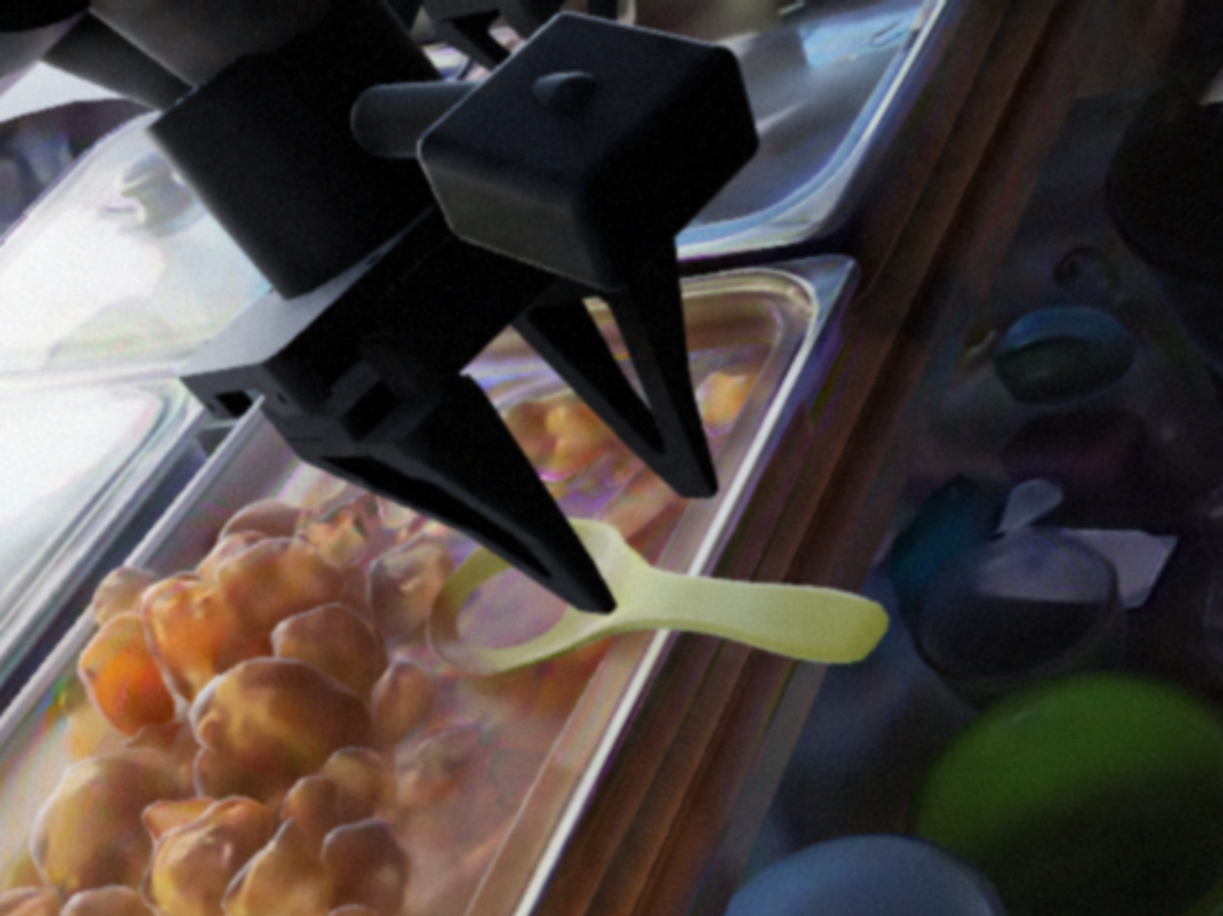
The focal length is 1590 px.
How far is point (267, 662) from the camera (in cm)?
47.0
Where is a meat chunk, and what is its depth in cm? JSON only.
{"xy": [90, 804], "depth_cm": 46.8}
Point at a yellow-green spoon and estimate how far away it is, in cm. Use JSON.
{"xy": [804, 614], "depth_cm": 36.1}
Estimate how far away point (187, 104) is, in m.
0.309
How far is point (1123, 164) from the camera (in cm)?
99.6
